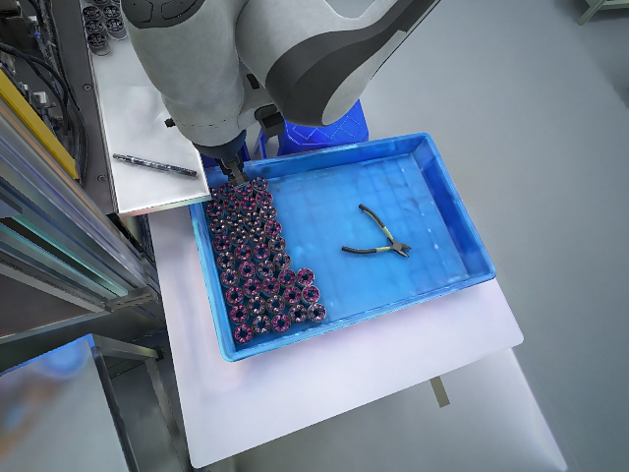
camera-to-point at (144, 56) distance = 11.3 inches
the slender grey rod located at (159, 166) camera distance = 23.9 inches
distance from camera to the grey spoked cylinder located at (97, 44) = 26.8 inches
